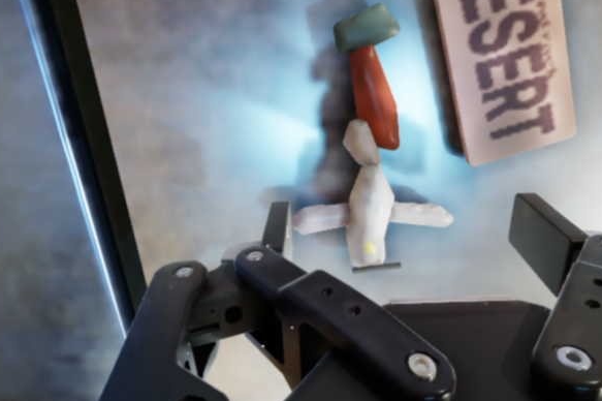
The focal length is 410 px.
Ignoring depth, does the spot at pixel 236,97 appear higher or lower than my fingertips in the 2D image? The spot at pixel 236,97 is higher in the 2D image.
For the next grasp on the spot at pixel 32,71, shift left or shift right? Easy: left.
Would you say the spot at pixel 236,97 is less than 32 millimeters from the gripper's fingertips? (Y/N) N.
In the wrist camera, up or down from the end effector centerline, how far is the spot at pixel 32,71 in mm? Shift 53 millimeters up to line up.
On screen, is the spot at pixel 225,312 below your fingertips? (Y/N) Y.
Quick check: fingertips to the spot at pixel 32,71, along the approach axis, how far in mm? 6 millimeters more.
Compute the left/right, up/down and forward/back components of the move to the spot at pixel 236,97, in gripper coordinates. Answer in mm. Move the gripper 64 millimeters left, 44 millimeters up and 7 millimeters forward.
